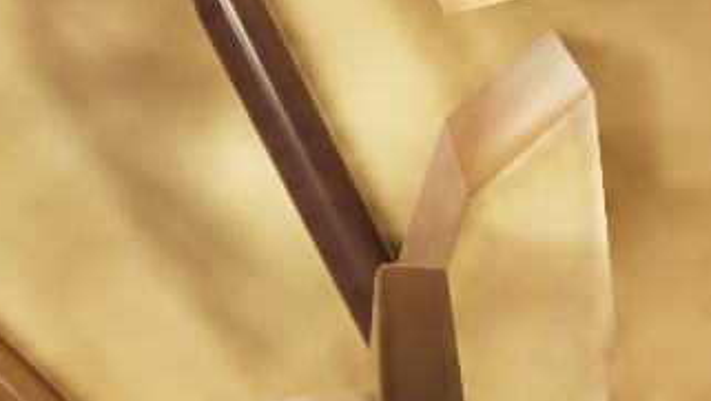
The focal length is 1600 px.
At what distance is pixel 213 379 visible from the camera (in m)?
0.224

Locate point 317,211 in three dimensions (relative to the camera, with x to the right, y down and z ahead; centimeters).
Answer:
(-0.5, 0.1, 20.7)

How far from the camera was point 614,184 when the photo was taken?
0.710 ft

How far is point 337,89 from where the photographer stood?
0.692ft

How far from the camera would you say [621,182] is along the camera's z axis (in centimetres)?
21.6

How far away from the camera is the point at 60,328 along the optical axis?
0.724 feet

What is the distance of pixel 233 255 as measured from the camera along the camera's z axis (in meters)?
0.218

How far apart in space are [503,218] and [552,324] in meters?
0.014

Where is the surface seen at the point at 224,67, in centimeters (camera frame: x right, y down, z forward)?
(-1.7, -1.7, 20.3)

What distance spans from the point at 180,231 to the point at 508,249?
5.3 cm

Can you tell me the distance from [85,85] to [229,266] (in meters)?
0.032

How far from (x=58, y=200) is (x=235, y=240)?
0.080ft

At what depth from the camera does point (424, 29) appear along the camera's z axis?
209 millimetres

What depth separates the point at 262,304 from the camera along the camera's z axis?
0.220 meters
